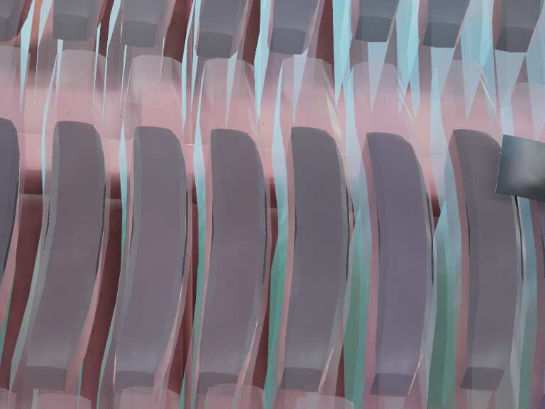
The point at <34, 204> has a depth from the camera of 55.2 centimetres.
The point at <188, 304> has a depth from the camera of 52.6 centimetres.
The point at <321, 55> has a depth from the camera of 60.8 centimetres.
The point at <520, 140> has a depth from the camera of 50.2 centimetres.
